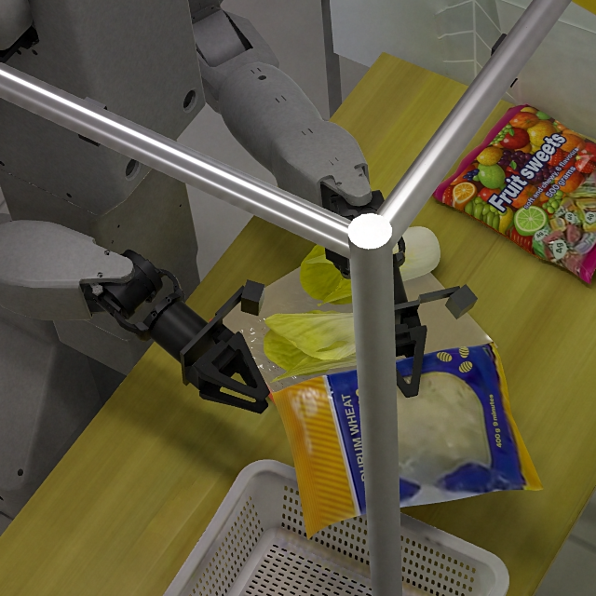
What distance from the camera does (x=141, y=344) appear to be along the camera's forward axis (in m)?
2.206

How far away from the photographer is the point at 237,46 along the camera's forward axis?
2.109 meters

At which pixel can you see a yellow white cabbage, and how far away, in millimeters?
(312, 354), 1976 millimeters

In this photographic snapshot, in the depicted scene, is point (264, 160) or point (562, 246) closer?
point (264, 160)

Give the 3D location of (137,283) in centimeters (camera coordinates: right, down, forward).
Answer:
(-18.8, -1.7, 185.3)

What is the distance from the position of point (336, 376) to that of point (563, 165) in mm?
589

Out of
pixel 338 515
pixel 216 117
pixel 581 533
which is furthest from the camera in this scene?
pixel 216 117

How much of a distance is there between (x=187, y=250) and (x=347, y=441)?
1.804 feet

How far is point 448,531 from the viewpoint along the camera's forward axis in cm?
193.1

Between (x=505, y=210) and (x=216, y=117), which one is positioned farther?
(x=216, y=117)

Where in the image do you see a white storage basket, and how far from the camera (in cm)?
(264, 477), 188.2 cm

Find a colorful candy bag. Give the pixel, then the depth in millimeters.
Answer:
[549, 208], 2154 millimeters

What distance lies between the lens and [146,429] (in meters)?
2.042

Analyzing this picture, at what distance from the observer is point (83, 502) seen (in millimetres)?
1987

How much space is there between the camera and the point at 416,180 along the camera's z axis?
0.807 metres

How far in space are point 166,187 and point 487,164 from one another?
18.02 inches

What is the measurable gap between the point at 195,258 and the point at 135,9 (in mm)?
591

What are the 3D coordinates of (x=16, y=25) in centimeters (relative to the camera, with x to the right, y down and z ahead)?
(-29.2, -28.2, 164.0)

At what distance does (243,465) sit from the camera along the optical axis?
78.84 inches

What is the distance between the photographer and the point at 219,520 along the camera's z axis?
183.9 cm
